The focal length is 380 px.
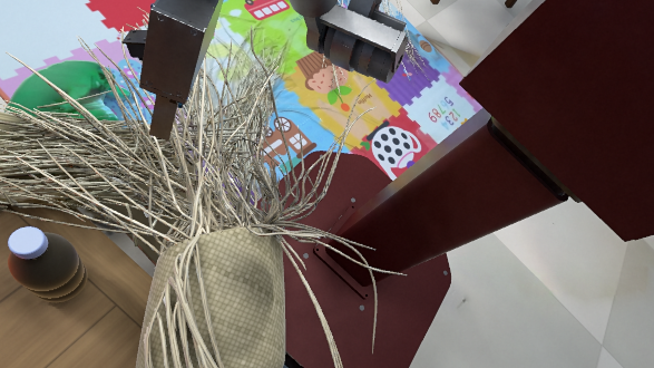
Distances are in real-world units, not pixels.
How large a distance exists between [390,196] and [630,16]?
0.406m

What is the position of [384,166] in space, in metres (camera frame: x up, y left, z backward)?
(0.069, -0.234, -1.525)

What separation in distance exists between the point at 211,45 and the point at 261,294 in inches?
47.78

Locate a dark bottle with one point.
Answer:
(49, 269)

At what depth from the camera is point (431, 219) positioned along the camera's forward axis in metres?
0.608

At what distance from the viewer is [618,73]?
0.331 metres

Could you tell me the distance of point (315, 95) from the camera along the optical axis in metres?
1.544

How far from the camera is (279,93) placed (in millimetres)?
1476

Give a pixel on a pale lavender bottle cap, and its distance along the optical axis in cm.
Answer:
[33,243], 42.9 cm

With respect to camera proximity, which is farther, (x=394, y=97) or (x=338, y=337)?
(x=394, y=97)

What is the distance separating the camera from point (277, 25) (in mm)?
1631

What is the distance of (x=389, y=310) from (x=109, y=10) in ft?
4.409

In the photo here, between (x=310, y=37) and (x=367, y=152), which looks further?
(x=367, y=152)

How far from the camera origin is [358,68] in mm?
496

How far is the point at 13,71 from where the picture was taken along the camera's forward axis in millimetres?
1128

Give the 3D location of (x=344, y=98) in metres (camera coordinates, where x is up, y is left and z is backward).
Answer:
(0.356, -0.076, -1.599)

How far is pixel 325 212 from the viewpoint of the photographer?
948mm

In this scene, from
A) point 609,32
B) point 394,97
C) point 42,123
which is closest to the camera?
point 609,32

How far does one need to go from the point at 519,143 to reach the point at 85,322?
2.180 feet
